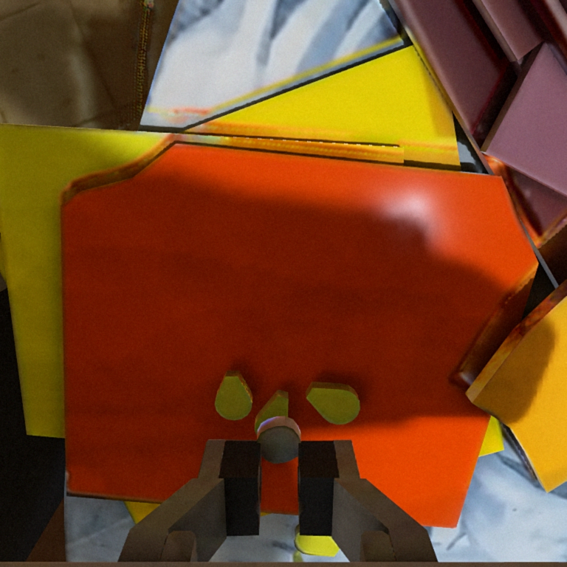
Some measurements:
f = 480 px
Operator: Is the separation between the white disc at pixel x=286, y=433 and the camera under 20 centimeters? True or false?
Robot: True.
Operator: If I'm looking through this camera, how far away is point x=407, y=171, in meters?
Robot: Around 0.140 meters.
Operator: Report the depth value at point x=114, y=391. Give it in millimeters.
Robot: It's about 163 millimeters away.
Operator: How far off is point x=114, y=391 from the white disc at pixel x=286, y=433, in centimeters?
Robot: About 6.9 centimeters, straight-line.
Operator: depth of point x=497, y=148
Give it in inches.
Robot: I'd say 5.3 inches.
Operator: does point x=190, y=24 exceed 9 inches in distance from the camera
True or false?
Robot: False.
